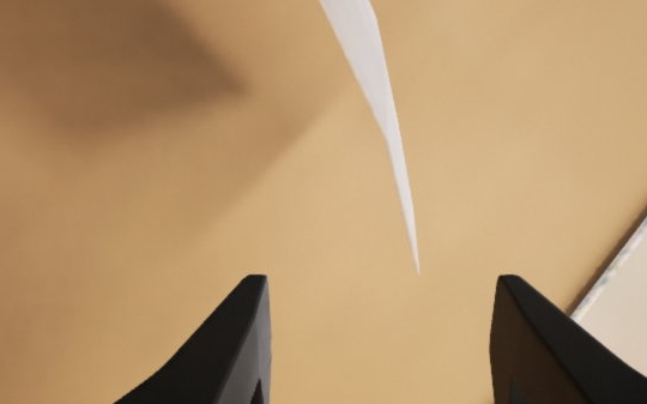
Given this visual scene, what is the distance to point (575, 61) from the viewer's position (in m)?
0.286

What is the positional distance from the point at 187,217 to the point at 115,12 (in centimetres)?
6.6

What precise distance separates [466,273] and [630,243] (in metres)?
0.054

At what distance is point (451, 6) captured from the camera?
28.2 cm

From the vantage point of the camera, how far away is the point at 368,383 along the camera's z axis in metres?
0.248

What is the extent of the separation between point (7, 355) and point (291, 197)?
8.9 cm

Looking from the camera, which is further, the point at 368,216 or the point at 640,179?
the point at 640,179

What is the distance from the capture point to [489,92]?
0.910ft

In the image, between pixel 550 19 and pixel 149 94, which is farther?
pixel 550 19

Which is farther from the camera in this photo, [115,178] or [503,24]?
[503,24]

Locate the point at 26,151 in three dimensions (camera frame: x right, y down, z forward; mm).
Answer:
(-83, -14, 245)

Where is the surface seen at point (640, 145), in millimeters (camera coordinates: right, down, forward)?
(104, -19, 283)

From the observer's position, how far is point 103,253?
242 millimetres

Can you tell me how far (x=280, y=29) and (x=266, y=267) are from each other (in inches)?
2.94

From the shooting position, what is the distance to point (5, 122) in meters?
0.246

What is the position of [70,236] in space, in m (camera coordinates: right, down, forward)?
(-0.070, 0.010, 0.242)

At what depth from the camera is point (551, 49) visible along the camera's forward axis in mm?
285

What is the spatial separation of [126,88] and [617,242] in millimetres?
159

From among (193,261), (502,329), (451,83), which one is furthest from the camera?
(451,83)

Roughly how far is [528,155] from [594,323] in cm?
5.6

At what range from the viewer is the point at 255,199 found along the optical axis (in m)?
0.254

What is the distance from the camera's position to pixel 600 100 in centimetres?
28.4

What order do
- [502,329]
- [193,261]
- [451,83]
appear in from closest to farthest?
[502,329]
[193,261]
[451,83]
